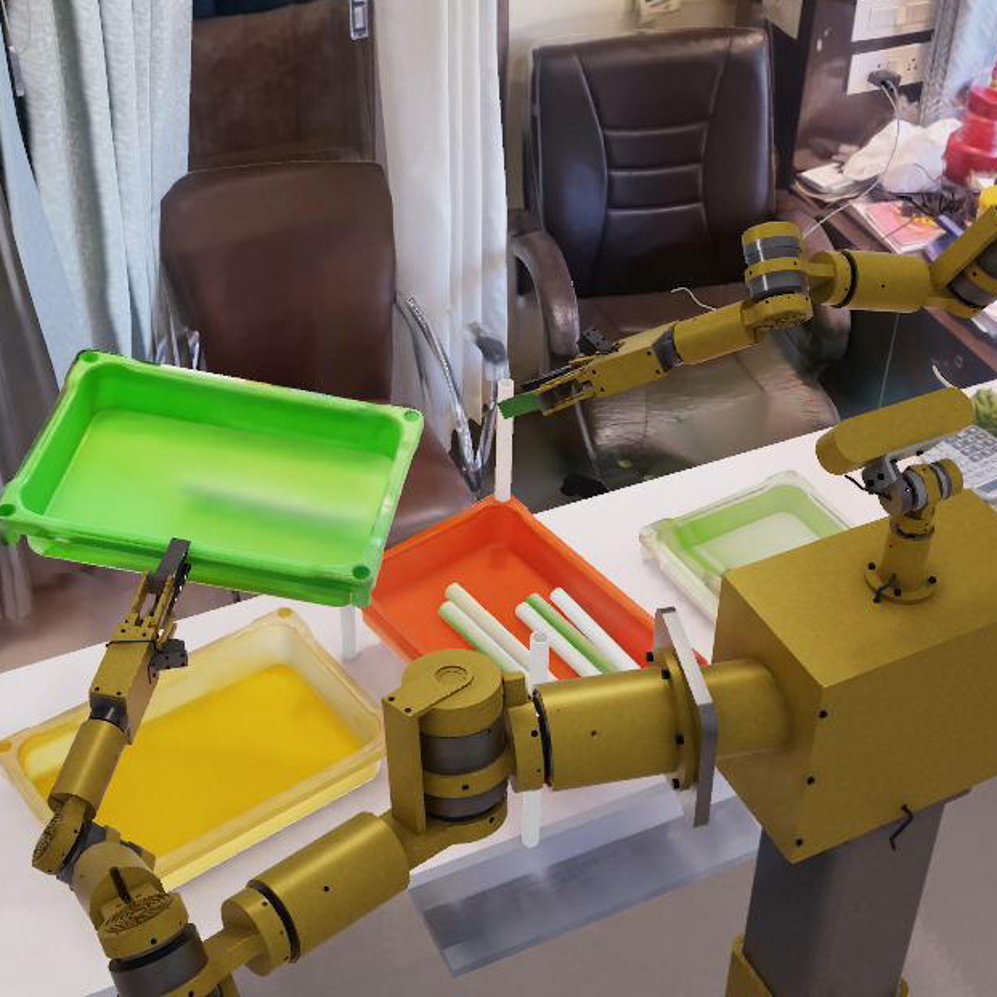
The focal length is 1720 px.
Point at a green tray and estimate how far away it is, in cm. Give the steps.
Position in the image: (145, 463)
Opposite edges: (32, 445), (394, 513)
Size in pixels = √((394 - 32)² + (513 - 445)²) = 368 px
Physical size ≈ 44.3 cm
Depth = focal length × physical size / size in pixels = 1720 × 44.3 / 368 = 207.1 cm
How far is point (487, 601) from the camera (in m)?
2.45
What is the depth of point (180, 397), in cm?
218.4
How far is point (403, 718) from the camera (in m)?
1.54
